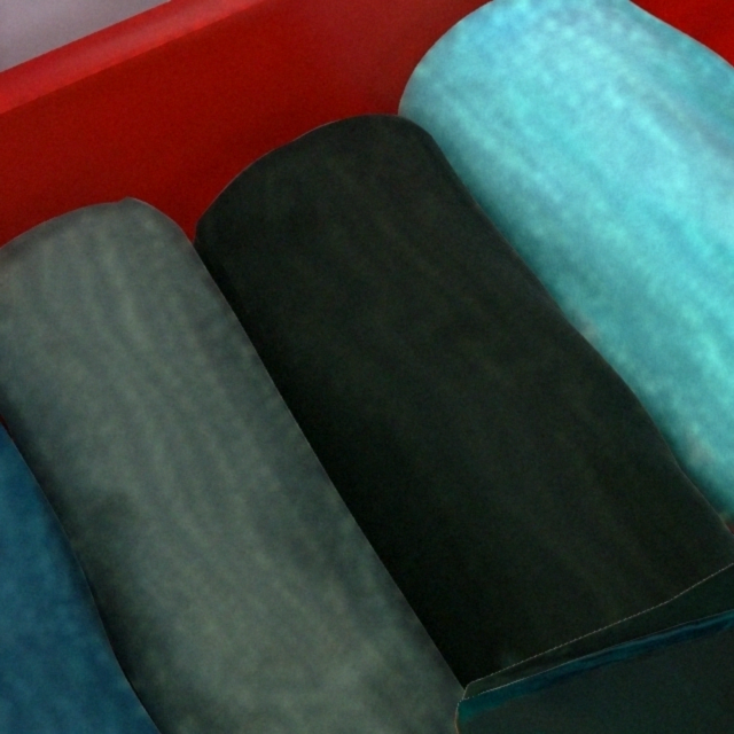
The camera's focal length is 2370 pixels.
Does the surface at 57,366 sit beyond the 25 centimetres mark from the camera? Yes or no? Yes
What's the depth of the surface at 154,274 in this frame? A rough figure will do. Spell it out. Sixty-three centimetres
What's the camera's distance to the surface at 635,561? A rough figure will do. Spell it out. Fifty-seven centimetres
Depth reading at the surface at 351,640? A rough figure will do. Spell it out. Fifty-six centimetres
